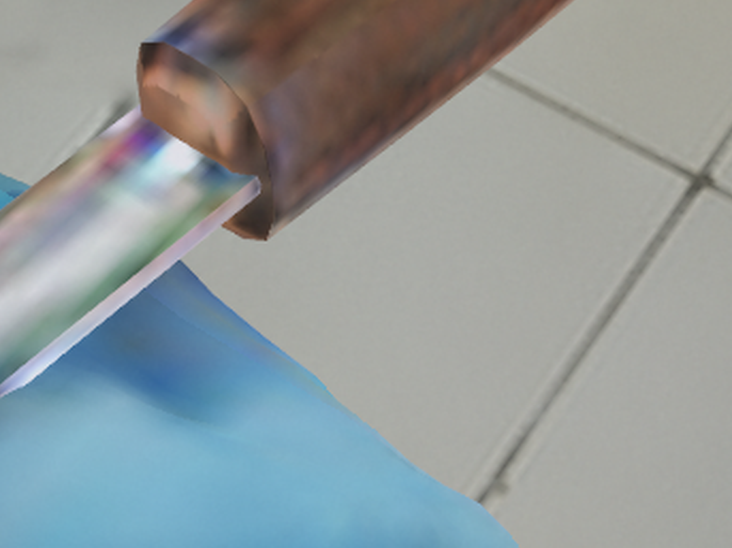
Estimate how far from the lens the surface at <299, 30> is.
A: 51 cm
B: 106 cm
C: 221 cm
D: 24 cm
D

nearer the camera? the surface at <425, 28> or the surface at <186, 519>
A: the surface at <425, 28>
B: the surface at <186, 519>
B

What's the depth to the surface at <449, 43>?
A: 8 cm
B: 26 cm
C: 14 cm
B

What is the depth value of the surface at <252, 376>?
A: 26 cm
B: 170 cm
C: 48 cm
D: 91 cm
A

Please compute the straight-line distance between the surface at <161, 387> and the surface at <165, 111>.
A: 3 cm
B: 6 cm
A

